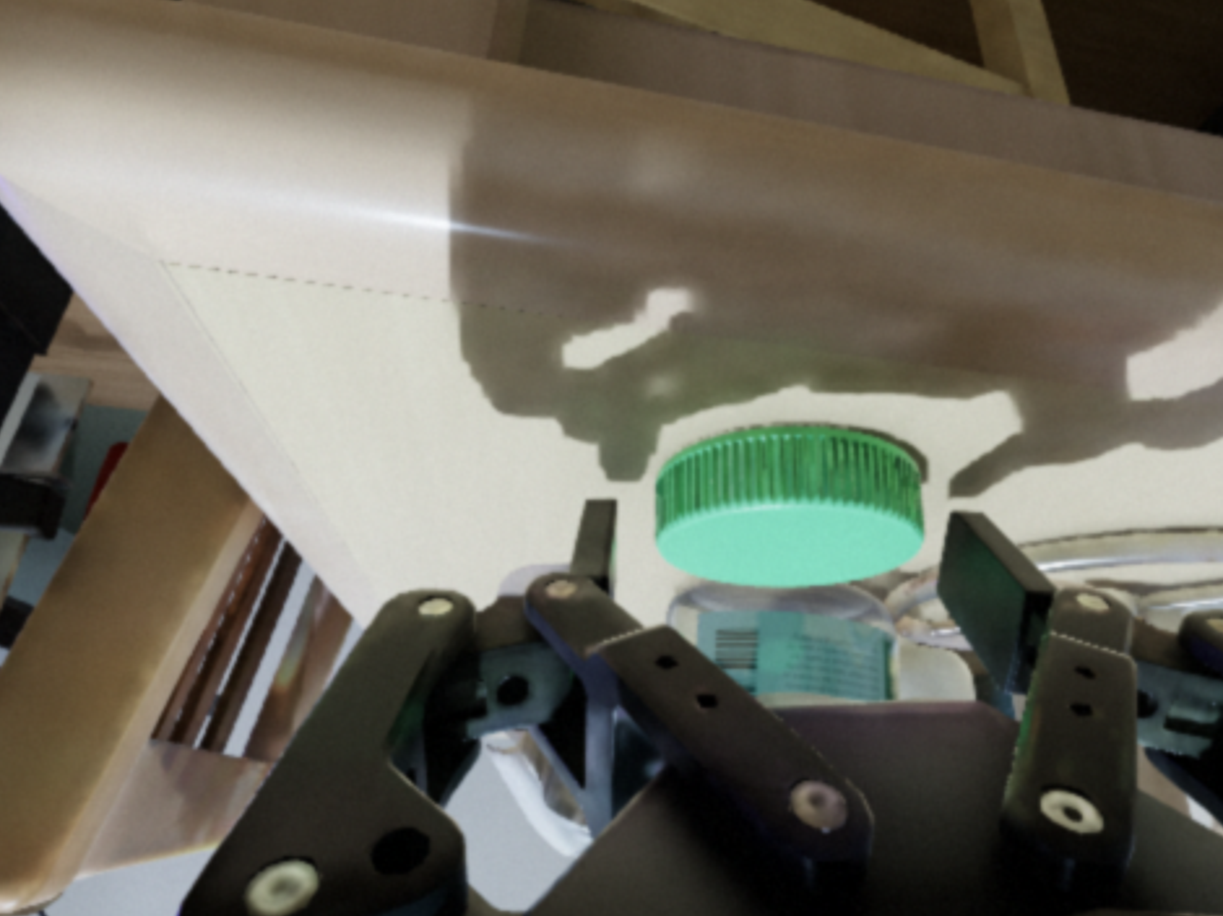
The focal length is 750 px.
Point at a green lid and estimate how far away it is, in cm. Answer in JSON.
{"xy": [831, 482], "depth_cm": 14.5}
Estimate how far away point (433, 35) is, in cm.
12.3
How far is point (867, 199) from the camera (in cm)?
11.0
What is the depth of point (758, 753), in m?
0.080
